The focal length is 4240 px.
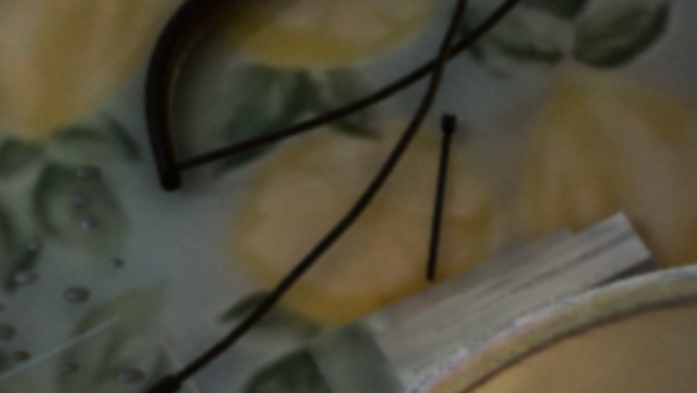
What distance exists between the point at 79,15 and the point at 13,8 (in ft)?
0.071

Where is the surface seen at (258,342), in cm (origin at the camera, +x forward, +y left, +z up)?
(130.3, 2.8, -4.5)

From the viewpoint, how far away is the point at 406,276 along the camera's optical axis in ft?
4.313

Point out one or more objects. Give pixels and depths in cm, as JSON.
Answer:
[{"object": "thin black rod", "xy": [447, 133], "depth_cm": 133.9}]

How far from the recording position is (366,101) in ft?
4.337

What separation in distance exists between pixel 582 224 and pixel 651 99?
0.165ft

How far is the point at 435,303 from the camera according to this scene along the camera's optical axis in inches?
51.49

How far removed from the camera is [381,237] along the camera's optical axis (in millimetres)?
1321

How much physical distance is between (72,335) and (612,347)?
176 mm

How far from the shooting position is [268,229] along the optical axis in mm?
1322

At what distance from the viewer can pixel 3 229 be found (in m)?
1.323

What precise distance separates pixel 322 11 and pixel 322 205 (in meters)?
0.072

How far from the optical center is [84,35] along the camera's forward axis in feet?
4.458

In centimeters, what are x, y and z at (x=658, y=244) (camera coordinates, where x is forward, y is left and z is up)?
(132.1, -9.7, -1.5)

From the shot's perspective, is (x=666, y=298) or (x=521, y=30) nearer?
(x=666, y=298)

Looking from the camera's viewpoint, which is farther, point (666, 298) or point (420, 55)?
point (420, 55)

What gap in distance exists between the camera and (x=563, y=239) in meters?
1.319
